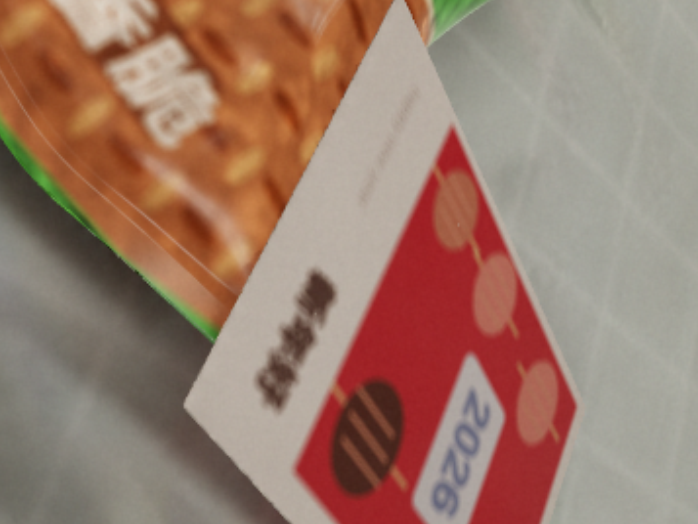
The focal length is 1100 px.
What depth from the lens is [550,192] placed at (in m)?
0.306

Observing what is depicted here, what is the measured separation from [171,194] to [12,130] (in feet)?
0.079

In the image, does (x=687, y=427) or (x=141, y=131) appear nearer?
(x=141, y=131)

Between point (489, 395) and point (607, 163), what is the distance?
0.366 ft

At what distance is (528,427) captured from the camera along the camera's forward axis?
0.267m

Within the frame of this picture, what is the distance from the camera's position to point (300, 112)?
0.591ft

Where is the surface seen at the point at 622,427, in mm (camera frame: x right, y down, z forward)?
(80, 48, 315)

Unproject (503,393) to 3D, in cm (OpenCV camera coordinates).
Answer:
(3.6, 3.1, 25.3)

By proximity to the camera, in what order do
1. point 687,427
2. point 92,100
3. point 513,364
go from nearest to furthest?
point 92,100, point 513,364, point 687,427

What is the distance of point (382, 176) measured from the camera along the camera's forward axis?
0.663 feet

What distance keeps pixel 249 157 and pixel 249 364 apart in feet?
0.106

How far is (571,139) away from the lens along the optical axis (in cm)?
31.7

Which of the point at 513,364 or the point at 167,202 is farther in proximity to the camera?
the point at 513,364

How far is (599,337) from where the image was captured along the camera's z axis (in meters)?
0.313

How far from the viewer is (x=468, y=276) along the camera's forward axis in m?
0.234

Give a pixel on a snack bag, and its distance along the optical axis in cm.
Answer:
(145, 12), 17.1 cm

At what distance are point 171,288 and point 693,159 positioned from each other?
0.818 ft

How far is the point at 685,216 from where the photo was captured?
1.178 feet
